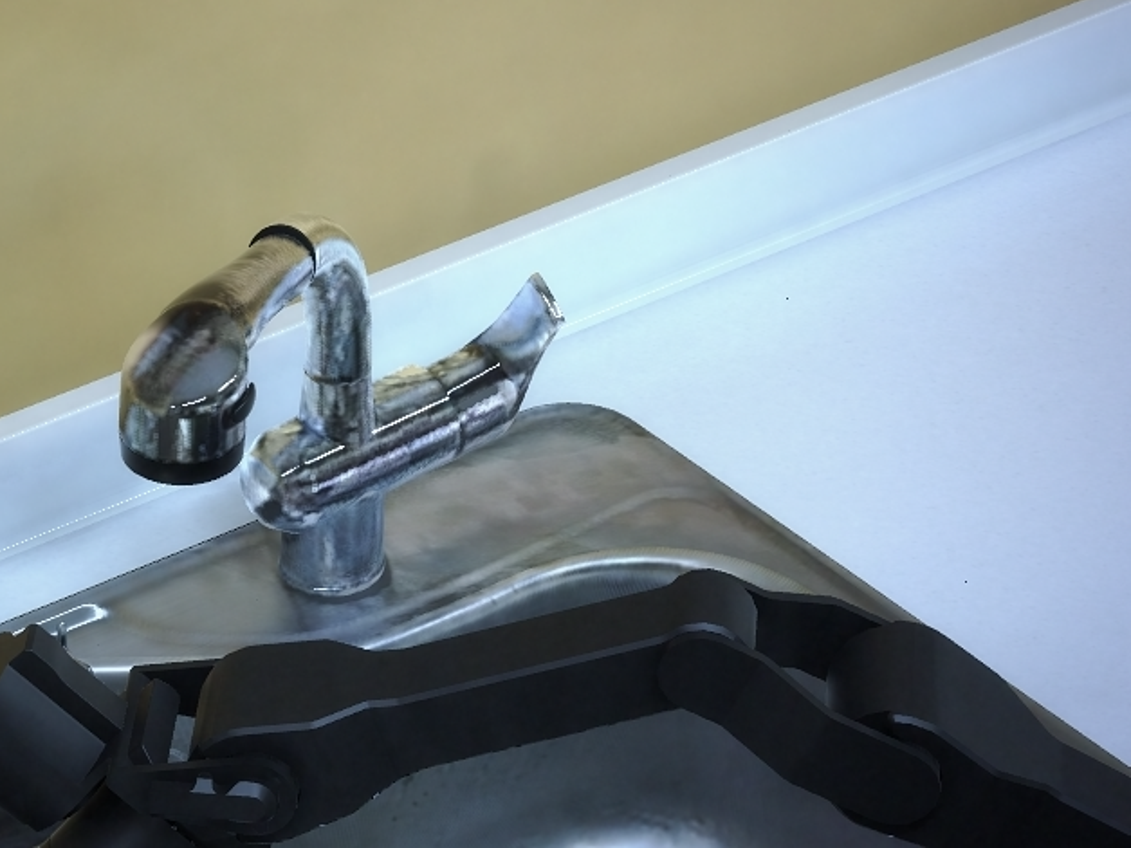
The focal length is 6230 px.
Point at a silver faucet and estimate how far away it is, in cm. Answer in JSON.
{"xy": [309, 471], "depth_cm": 290.5}
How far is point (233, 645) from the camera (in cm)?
293.0
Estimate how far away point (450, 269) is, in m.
3.08
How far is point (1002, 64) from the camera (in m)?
3.26
